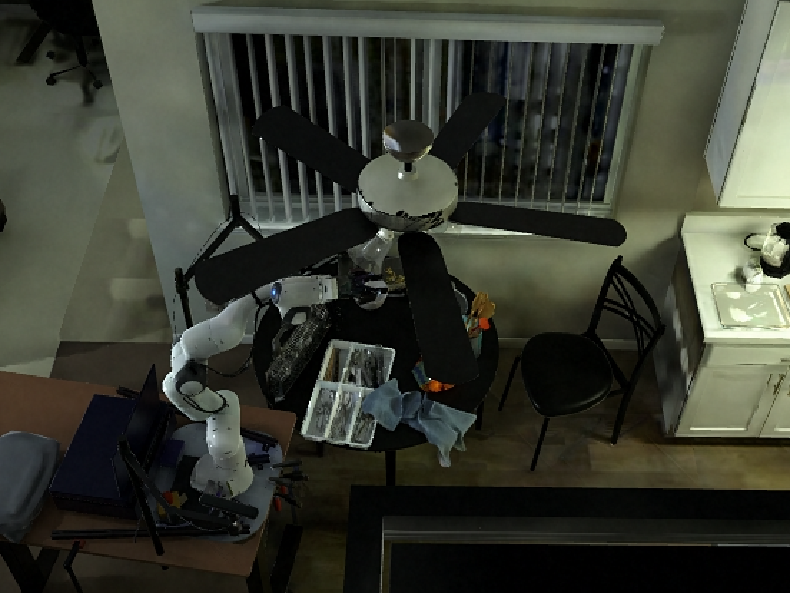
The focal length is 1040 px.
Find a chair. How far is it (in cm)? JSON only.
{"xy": [545, 365], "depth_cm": 480.6}
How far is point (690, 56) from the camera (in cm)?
415.3
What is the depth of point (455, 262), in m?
5.00
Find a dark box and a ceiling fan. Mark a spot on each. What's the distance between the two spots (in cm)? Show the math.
Dark box: pixel (69, 504), depth ≈ 365.6 cm
Ceiling fan: pixel (417, 176), depth ≈ 298.1 cm
Gap in the image plane ≈ 167.2 cm
Depth gap = 365.6 - 298.1 = 67.5 cm
Straight-line distance = √(gap in the image plane² + depth gap²) = √(167.2² + 67.5²) = 180.3 cm
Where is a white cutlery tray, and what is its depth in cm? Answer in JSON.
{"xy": [315, 396], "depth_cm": 428.0}
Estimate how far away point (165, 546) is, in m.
3.62
